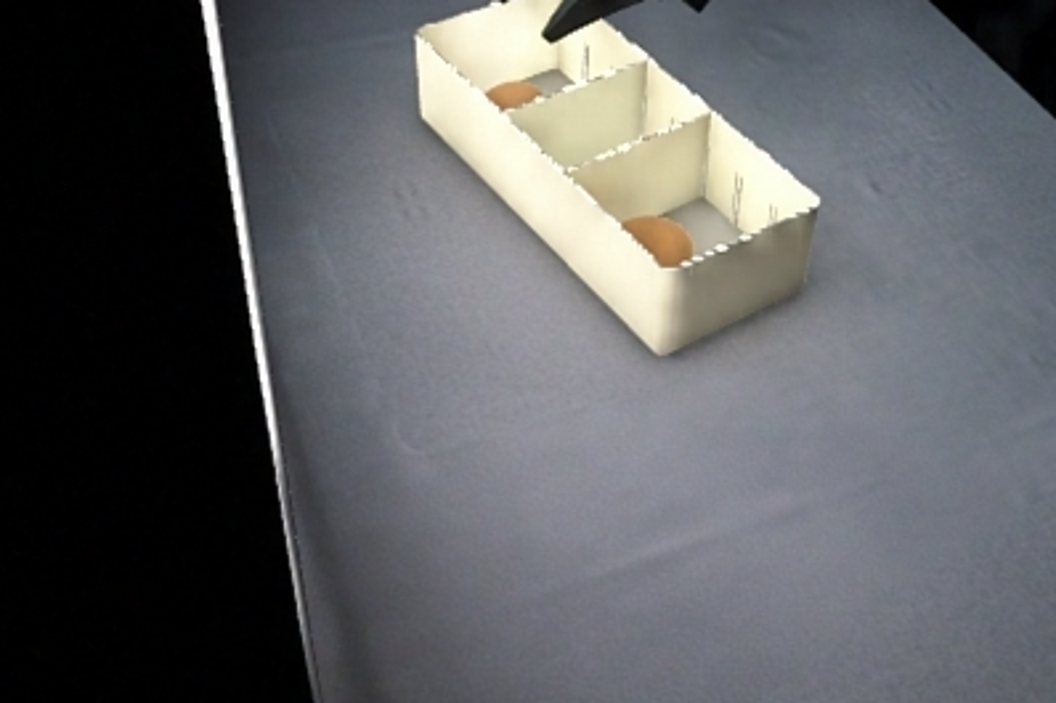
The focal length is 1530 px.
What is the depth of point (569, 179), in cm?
90.3
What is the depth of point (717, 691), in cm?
72.9
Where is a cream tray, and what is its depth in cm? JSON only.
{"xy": [752, 263], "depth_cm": 89.6}
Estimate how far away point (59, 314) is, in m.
0.415
